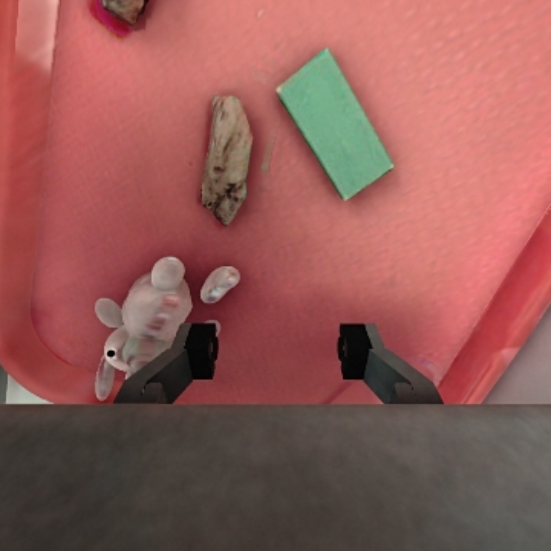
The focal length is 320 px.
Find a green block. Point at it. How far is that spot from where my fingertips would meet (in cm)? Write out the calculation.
Where the fingertips would meet: at (277, 333), depth ~ 14.5 cm
Green block: at (343, 158), depth ~ 15.8 cm
Forward = object depth - fingertip depth = 15.8 - 14.5 = 1.3 cm
Right of the fingertips ~ 3.2 cm
Down from the fingertips ~ -8.2 cm
Distance = sqrt(forward**2 + right**2 + down**2) = sqrt(1.3**2 + 3.2**2 + (-8.2)**2) = 8.9 cm
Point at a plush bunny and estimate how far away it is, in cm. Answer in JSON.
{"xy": [172, 300], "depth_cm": 17.0}
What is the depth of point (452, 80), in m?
0.16
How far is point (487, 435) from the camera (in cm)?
8.4
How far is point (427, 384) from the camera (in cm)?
10.8
